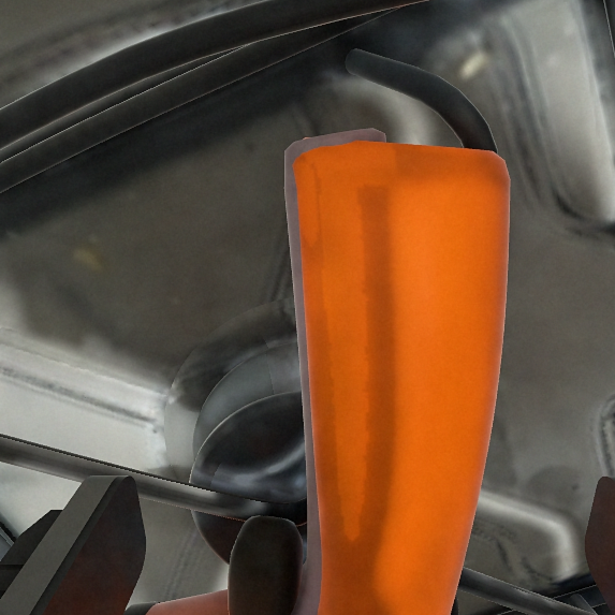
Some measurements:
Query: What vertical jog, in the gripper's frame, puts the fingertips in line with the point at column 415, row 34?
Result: Up by 3.4 inches.
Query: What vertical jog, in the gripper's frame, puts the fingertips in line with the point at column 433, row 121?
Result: Up by 2.7 inches.
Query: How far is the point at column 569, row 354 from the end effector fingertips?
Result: 3.4 inches.
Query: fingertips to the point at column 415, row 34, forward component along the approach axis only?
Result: 2.2 inches.
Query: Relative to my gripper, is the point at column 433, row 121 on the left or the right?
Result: Right.
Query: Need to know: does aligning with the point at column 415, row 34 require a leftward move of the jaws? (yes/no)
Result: No.
